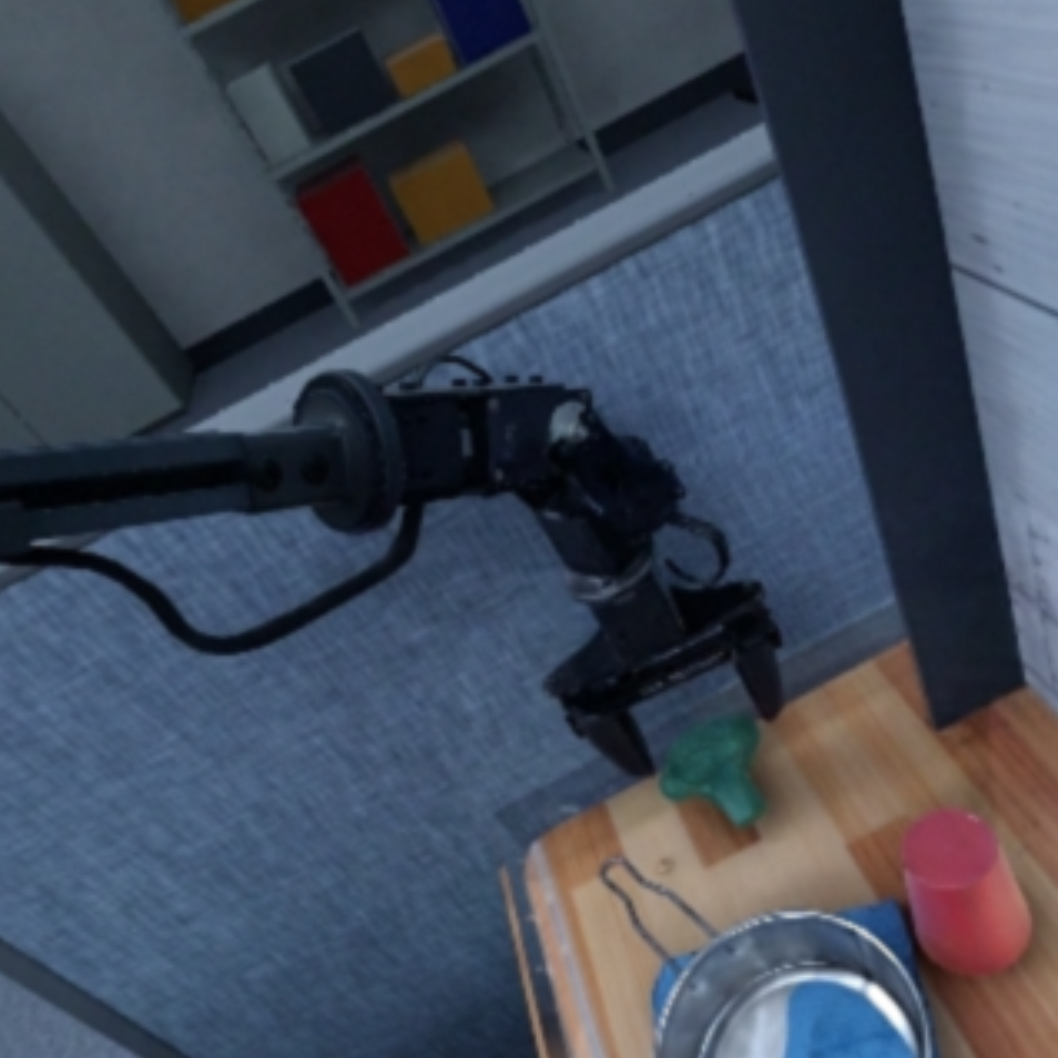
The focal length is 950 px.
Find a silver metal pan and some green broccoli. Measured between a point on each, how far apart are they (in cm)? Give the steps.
Silver metal pan: at (743, 1019), depth ≈ 36.5 cm
Green broccoli: at (713, 763), depth ≈ 42.4 cm
Offset across the image ≈ 8.9 cm
Depth offset = 42.4 - 36.5 = 5.9 cm
Distance = sqrt(offset across the image^2 + depth offset^2) = sqrt(8.9^2 + 5.9^2) = 10.7 cm
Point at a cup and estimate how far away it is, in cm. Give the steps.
Location: (963, 919)
Edges: (935, 812), (989, 974)
Span in pixels = sqrt((989 - 935)^2 + (974 - 812)^2) = 171 px
True span ≈ 6.3 cm
Depth = focal length * true span / span in pixels = 950 * 6.3 / 171 = 35.0 cm
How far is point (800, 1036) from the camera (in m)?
0.352
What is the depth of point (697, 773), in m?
0.422
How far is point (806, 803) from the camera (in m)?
0.436
